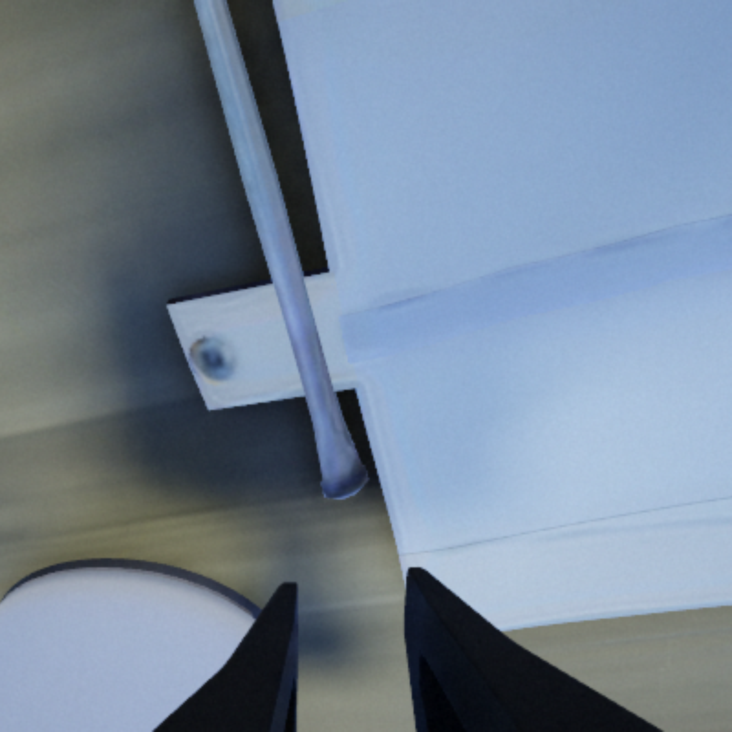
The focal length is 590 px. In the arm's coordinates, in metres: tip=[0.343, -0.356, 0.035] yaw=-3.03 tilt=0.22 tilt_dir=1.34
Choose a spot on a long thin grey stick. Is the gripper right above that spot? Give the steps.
Long thin grey stick: pixel (312, 361)
Going straight down, the gripper lands at: (354, 419)
Error right in the image ≈ -0.011 m
Error up in the image ≈ 0.022 m
Image right, in the arm's axes = (cos(yaw), sin(yaw)) = (cos(-3.03), sin(-3.03)) = (-0.994, -0.111)
Image up, in the arm's axes = (-sin(yaw), cos(yaw)) = (0.111, -0.994)
Move = error right × image right + error up × image up = -0.011 × (-0.994, -0.111) + 0.022 × (0.111, -0.994) = (0.013, -0.021) m
New position = tip + move = (0.343, -0.356) + (0.013, -0.021) = (0.356, -0.377) m
Length of the move = √(0.013² + (-0.021)²) = 0.025 m
Lined up (within 0.02 m)? 0.025 ≥ 0.02, so no
